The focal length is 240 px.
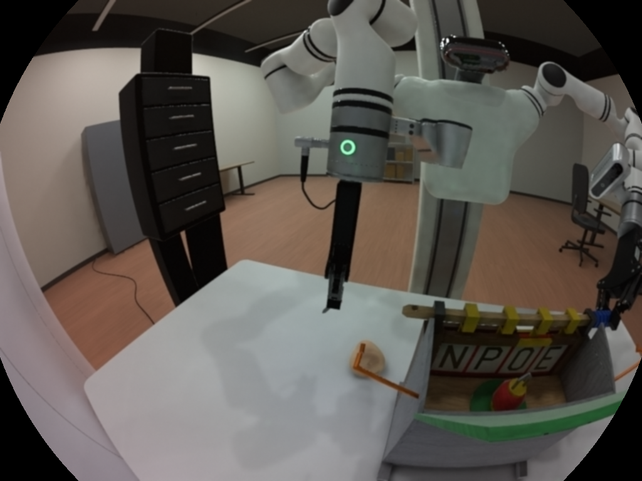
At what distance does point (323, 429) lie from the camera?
250 mm

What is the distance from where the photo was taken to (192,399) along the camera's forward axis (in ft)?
0.924

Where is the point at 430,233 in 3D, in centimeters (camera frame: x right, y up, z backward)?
(33.5, 2.2, -66.9)

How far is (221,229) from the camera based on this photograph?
114.2 centimetres

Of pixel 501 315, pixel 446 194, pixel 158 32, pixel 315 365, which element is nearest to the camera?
pixel 501 315

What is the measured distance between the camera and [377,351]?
0.336 m

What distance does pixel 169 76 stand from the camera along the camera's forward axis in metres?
0.634

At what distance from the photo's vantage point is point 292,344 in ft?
1.330

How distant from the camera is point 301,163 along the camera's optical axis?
22.0 centimetres

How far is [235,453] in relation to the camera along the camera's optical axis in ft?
0.689

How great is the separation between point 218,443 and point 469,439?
0.310 metres

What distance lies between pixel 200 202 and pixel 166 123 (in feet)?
1.241

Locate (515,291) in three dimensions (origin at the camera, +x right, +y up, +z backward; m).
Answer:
(1.601, -0.420, -1.440)

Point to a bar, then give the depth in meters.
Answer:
[409,308], 0.193 meters

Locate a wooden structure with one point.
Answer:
(437, 433)

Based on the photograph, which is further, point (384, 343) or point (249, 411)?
point (384, 343)

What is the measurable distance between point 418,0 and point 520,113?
1.444 feet

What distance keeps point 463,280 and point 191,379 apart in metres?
0.802

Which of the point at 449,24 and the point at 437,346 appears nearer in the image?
the point at 437,346
